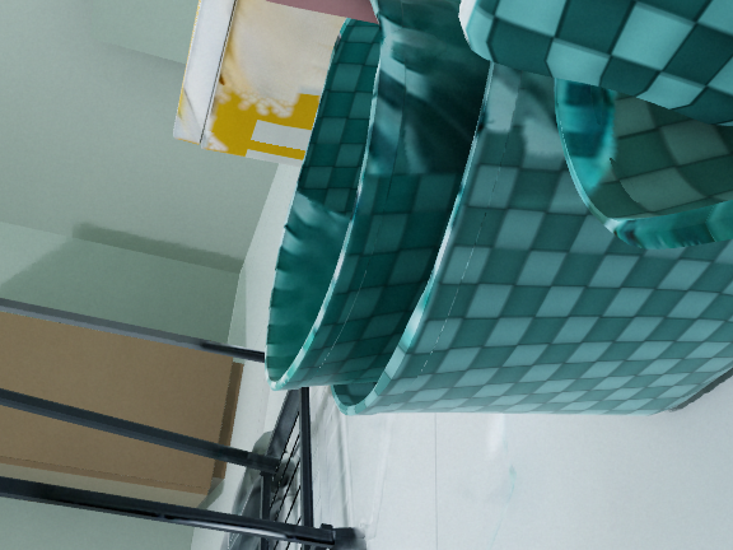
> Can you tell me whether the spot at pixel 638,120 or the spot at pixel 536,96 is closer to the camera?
the spot at pixel 638,120
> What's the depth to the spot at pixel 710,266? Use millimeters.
373 mm
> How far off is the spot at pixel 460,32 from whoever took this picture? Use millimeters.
404 mm
